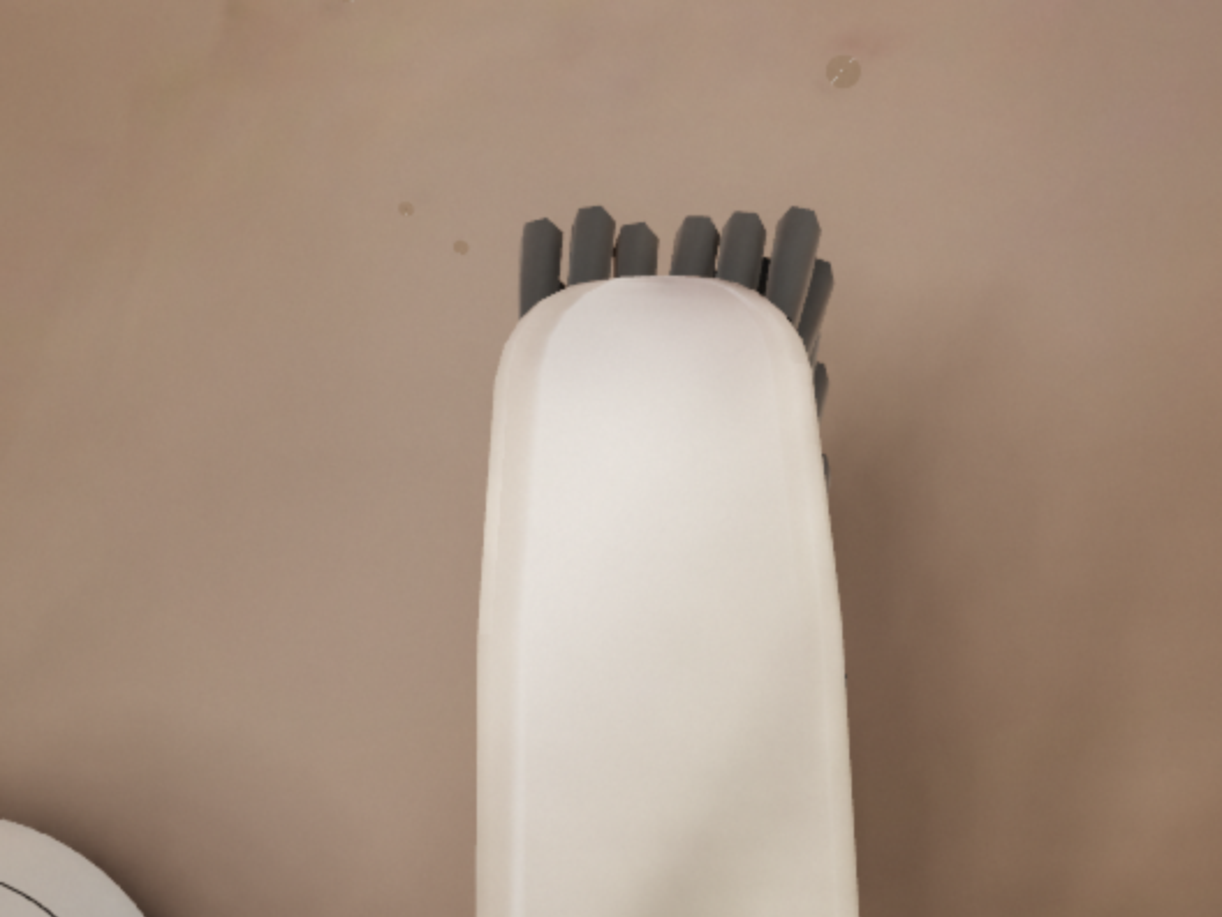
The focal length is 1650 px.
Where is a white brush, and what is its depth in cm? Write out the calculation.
Position in the image: (605, 427)
Endpoints: (476, 658), (844, 658)
Size in the image = 844 - 476 = 368 px
True size ≈ 3.4 cm
Depth = focal length * true size / size in the image = 1650 * 3.4 / 368 = 15.2 cm
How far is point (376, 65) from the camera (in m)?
0.285
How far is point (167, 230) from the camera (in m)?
0.283
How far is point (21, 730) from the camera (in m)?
0.276
